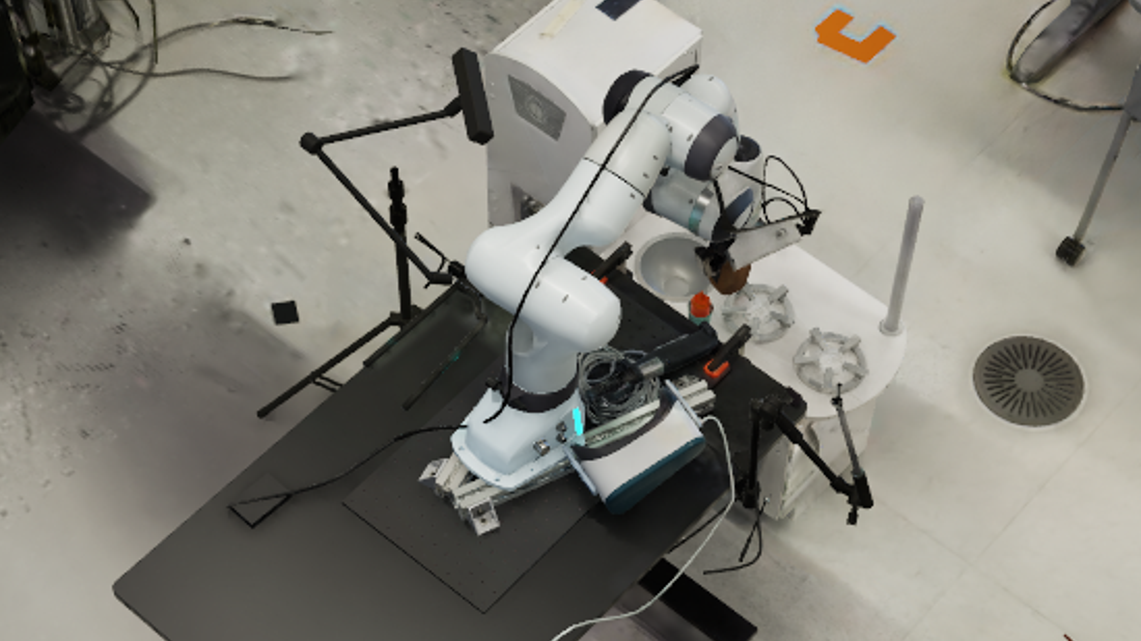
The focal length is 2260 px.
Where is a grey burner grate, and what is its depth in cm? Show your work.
Position in the image: (822, 351)
Edges: (794, 356), (866, 368)
Size in pixels = sqrt((866 - 794)^2 + (368 - 356)^2) = 73 px
Real size ≈ 13.2 cm
Distance = focal length * real size / size in pixels = 2260 * 13.2 / 73 = 408.7 cm
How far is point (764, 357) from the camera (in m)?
4.123
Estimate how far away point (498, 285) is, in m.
3.301
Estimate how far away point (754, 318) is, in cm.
414.1
